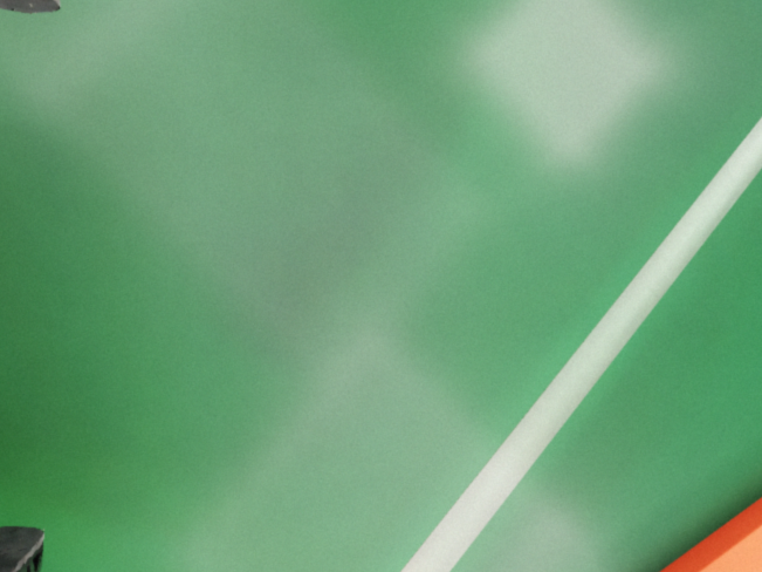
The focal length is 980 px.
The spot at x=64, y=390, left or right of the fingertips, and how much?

1.9 cm left

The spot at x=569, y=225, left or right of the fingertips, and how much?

10.4 cm right

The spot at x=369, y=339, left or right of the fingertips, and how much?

4.8 cm right

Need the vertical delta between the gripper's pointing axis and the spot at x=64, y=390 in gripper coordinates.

3.0 cm down

